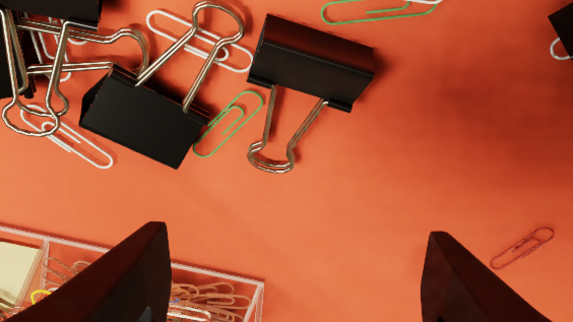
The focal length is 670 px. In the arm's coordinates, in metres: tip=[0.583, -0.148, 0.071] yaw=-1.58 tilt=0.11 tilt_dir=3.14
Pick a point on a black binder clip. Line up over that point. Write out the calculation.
Black binder clip: pixel (81, 10)
Spot straight below the gripper: (307, 18)
Gap right in the image: about -0.057 m
Gap up in the image: about 0.006 m
Image right, in the arm's axes = (cos(yaw), sin(yaw)) = (cos(-1.58), sin(-1.58)) = (-0.009, -1.000)
Image up, in the arm's axes = (-sin(yaw), cos(yaw)) = (1.000, -0.009)
Move = gap right * image right + gap up * image up = -0.057 * (-0.009, -1.000) + 0.006 * (1.000, -0.009) = (0.007, 0.057) m
Target = tip + move = (0.583, -0.148) + (0.007, 0.057) = (0.590, -0.091) m
Distance to move = sqrt(0.007^2 + 0.057^2) = 0.057 m
Lined up before moving (within 0.02 m)? 0.057 >= 0.02, so no
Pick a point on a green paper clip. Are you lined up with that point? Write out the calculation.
Green paper clip: pixel (226, 110)
Spot straight below the gripper: (307, 18)
Gap right in the image: about -0.024 m
Gap up in the image: about -0.030 m
Image right, in the arm's axes = (cos(yaw), sin(yaw)) = (cos(-1.58), sin(-1.58)) = (-0.009, -1.000)
Image up, in the arm's axes = (-sin(yaw), cos(yaw)) = (1.000, -0.009)
Move = gap right * image right + gap up * image up = -0.024 * (-0.009, -1.000) + (-0.030) * (1.000, -0.009) = (-0.030, 0.024) m
Target = tip + move = (0.583, -0.148) + (-0.030, 0.024) = (0.553, -0.124) m
Distance to move = sqrt((-0.030)^2 + 0.024^2) = 0.038 m
Lined up (within 0.02 m)? 0.038 >= 0.02, so no
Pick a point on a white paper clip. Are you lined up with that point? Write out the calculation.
White paper clip: pixel (52, 137)
Spot straight below the gripper: (307, 18)
Gap right in the image: about -0.078 m
Gap up in the image: about -0.044 m
Image right, in the arm's axes = (cos(yaw), sin(yaw)) = (cos(-1.58), sin(-1.58)) = (-0.009, -1.000)
Image up, in the arm's axes = (-sin(yaw), cos(yaw)) = (1.000, -0.009)
Move = gap right * image right + gap up * image up = -0.078 * (-0.009, -1.000) + (-0.044) * (1.000, -0.009) = (-0.043, 0.078) m
Target = tip + move = (0.583, -0.148) + (-0.043, 0.078) = (0.540, -0.070) m
Distance to move = sqrt((-0.043)^2 + 0.078^2) = 0.089 m
Lined up (within 0.02 m)? 0.089 >= 0.02, so no
